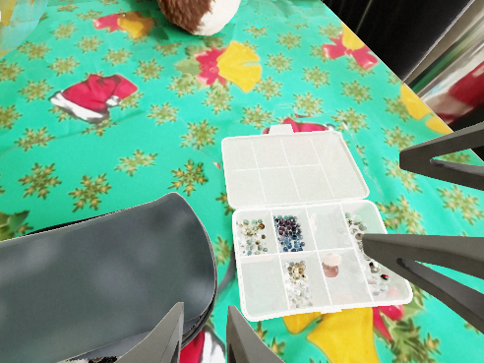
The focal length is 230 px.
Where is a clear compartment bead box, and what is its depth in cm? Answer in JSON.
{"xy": [265, 173], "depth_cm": 24.2}
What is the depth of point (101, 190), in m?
0.251
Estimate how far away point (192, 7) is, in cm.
32.7
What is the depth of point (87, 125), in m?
0.292
